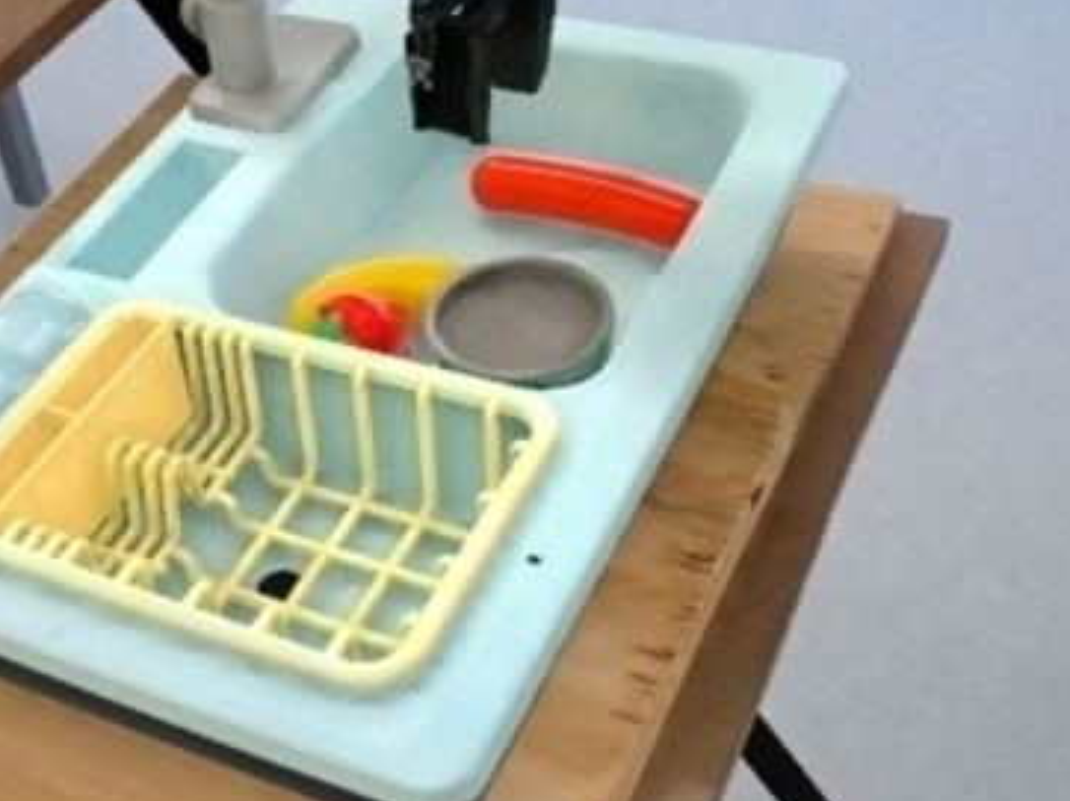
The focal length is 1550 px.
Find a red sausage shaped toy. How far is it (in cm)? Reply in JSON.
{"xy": [518, 193], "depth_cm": 66.8}
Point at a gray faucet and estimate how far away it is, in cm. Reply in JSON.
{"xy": [297, 84], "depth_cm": 66.3}
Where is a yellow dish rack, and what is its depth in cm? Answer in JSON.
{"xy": [66, 427], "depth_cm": 54.0}
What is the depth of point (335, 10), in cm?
72.1
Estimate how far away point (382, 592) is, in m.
0.531
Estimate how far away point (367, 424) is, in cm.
54.4
